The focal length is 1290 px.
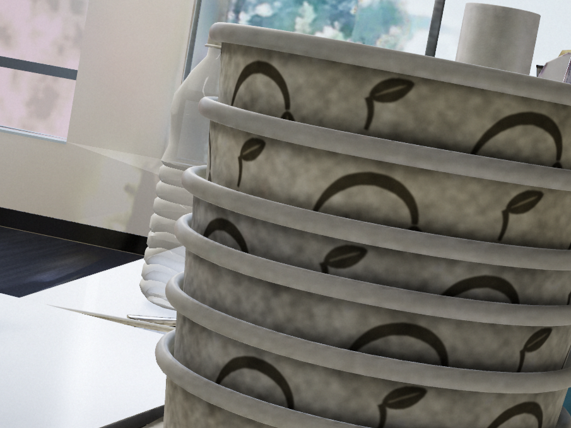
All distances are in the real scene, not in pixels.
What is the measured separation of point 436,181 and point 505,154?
1.4 centimetres

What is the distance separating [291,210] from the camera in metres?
0.227

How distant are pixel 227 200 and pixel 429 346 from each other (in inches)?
1.79

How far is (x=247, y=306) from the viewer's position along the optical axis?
23.6 centimetres

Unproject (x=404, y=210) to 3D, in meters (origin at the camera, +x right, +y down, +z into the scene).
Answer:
(0.021, -0.001, 0.225)

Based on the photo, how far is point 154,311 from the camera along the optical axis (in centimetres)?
88.8

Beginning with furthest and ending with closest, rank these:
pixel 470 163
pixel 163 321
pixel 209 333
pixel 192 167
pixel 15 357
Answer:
pixel 163 321, pixel 15 357, pixel 192 167, pixel 209 333, pixel 470 163

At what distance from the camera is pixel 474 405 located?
23.2cm

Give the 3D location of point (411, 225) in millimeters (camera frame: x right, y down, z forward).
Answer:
(22, 2, 225)

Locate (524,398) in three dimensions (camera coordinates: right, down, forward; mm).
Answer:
(44, 34, 238)

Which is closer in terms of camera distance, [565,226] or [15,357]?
[565,226]

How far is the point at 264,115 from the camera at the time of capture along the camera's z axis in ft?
0.760

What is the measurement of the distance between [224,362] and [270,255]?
0.076 ft

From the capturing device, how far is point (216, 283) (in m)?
0.243

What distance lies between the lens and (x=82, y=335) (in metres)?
0.744

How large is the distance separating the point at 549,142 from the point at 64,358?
486mm

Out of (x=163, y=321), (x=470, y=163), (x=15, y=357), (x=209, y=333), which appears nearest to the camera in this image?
(x=470, y=163)

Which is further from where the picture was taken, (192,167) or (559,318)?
(192,167)

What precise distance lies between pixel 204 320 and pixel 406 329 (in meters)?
0.039

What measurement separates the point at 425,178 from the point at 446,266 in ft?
0.053

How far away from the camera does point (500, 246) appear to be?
0.225m

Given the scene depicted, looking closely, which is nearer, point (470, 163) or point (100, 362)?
point (470, 163)

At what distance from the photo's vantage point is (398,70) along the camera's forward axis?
220mm
